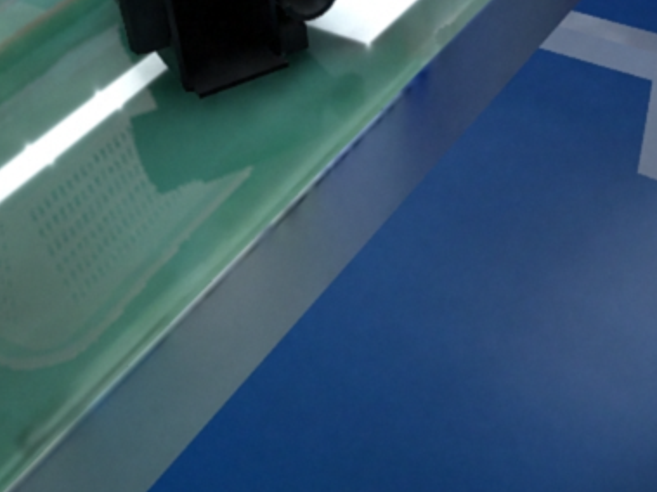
In the real scene, pixel x=193, y=75 and pixel x=297, y=38 are separated by 32 mm, point to point.
The estimated depth of pixel x=195, y=64 from the camera is 309 mm.
From where the picture was taken, pixel x=193, y=75 is about 305 mm away.
Pixel x=297, y=38 sits 305 mm from the camera.
The photo places pixel x=186, y=26 at a depth of 324 mm.
